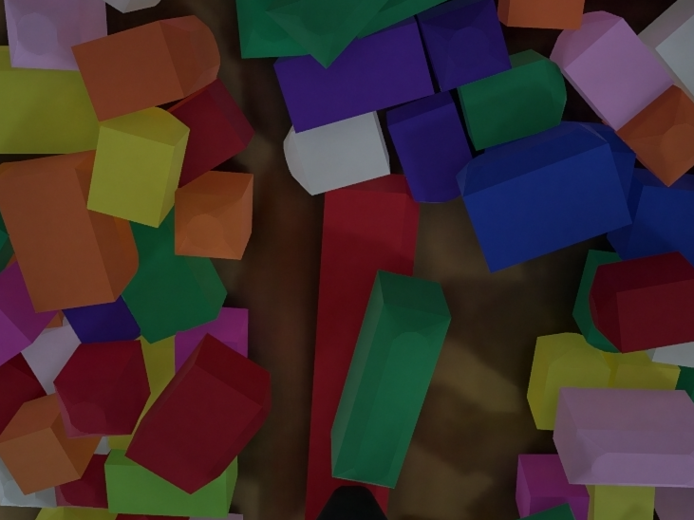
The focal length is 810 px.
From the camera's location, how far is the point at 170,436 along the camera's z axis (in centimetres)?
9.8

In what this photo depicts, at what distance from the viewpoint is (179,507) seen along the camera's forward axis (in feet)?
0.362

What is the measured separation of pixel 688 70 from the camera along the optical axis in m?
0.090

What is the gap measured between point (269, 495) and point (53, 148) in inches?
2.42

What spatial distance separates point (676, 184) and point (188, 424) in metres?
0.065

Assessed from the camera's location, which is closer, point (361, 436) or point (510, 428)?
point (361, 436)

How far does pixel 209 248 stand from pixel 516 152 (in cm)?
3.7

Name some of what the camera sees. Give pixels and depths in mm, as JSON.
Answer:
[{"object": "loose blue brick", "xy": [562, 187], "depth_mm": 87}, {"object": "loose orange brick", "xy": [43, 462], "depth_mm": 100}, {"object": "loose yellow brick", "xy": [127, 155], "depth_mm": 87}, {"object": "loose red brick", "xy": [648, 317], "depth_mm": 93}]

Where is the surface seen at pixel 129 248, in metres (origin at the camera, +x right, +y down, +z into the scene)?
(-0.025, -0.001, 0.095)

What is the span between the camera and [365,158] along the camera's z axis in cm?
9.5

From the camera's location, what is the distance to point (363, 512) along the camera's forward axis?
9.9cm

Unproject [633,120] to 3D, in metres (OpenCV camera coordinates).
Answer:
(0.033, -0.016, 0.093)

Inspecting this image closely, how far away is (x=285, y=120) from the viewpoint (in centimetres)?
10.2

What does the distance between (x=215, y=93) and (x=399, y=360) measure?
3.7 centimetres

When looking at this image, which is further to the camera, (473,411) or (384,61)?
(473,411)

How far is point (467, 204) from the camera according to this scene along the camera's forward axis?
0.088 meters

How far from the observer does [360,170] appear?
9.5cm
